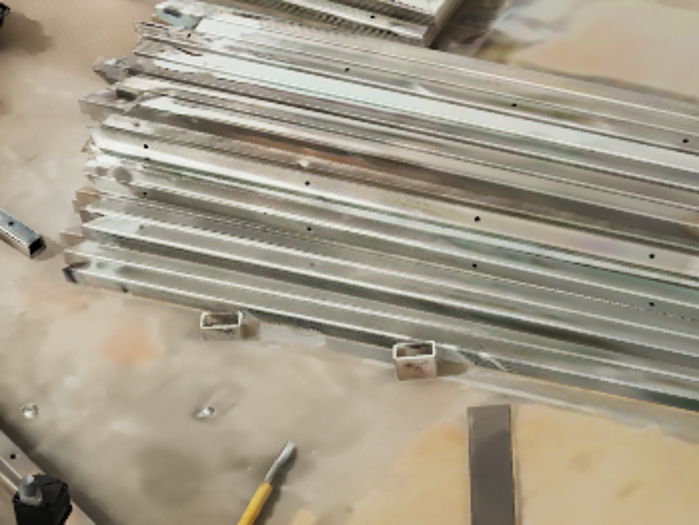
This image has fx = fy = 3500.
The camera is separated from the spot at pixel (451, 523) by 2.3 m.
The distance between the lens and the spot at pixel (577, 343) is 2.4 m.
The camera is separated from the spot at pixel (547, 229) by 2.4 m.
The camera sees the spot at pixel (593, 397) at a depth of 2.3 m.
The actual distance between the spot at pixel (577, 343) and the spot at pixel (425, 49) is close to 0.3 m.
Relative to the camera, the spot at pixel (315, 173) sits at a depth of 2.4 m.
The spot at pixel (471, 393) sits 2.4 m from the camera.
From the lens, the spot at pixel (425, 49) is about 2.5 m away.
